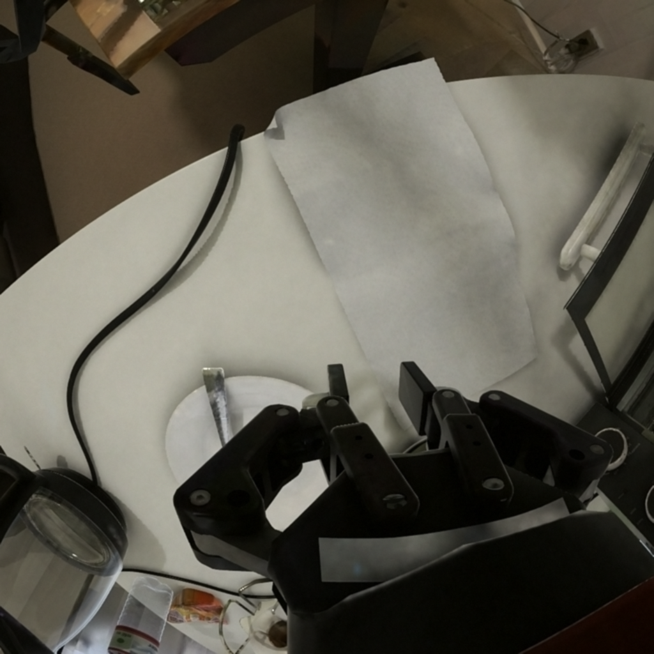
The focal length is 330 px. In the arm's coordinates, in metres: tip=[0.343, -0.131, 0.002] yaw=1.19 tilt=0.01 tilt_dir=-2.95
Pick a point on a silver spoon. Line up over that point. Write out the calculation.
Silver spoon: pixel (220, 409)
Where the gripper would land: (349, 331)
Offset right in the picture ≈ -0.101 m
Offset up in the picture ≈ -0.054 m
Picture right, in the arm's axes = (cos(yaw), sin(yaw)) = (cos(1.19), sin(1.19)) = (0.372, 0.928)
Picture up, in the arm's axes = (-sin(yaw), cos(yaw)) = (-0.928, 0.372)
Move = offset right × picture right + offset up × picture up = -0.101 × (0.372, 0.928) + (-0.054) × (-0.928, 0.372) = (0.013, -0.114) m
Target = tip + move = (0.343, -0.131) + (0.013, -0.114) = (0.356, -0.245) m
Length of the move = √(0.013² + (-0.114)²) = 0.115 m
Lined up already (within 0.02 m)? 0.115 ≥ 0.02, so no
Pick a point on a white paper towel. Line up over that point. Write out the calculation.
White paper towel: pixel (394, 195)
Where the gripper would land: (349, 331)
Offset right in the picture ≈ 0.033 m
Offset up in the picture ≈ 0.103 m
Picture right, in the arm's axes = (cos(yaw), sin(yaw)) = (cos(1.19), sin(1.19)) = (0.372, 0.928)
Picture up, in the arm's axes = (-sin(yaw), cos(yaw)) = (-0.928, 0.372)
Move = offset right × picture right + offset up × picture up = 0.033 × (0.372, 0.928) + 0.103 × (-0.928, 0.372) = (-0.083, 0.069) m
Target = tip + move = (0.343, -0.131) + (-0.083, 0.069) = (0.260, -0.062) m
Length of the move = √((-0.083)² + 0.069²) = 0.108 m
Lined up already (within 0.02 m)? 0.108 ≥ 0.02, so no
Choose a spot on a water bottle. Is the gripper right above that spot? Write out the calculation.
Water bottle: pixel (149, 599)
Where the gripper would land: (349, 331)
Offset right in the picture ≈ -0.264 m
Offset up in the picture ≈ -0.360 m
Picture right, in the arm's axes = (cos(yaw), sin(yaw)) = (cos(1.19), sin(1.19)) = (0.372, 0.928)
Picture up, in the arm's axes = (-sin(yaw), cos(yaw)) = (-0.928, 0.372)
Move = offset right × picture right + offset up × picture up = -0.264 × (0.372, 0.928) + (-0.360) × (-0.928, 0.372) = (0.236, -0.379) m
Target = tip + move = (0.343, -0.131) + (0.236, -0.379) = (0.579, -0.510) m
Length of the move = √(0.236² + (-0.379)²) = 0.446 m
Lined up (within 0.02 m)? 0.446 ≥ 0.02, so no
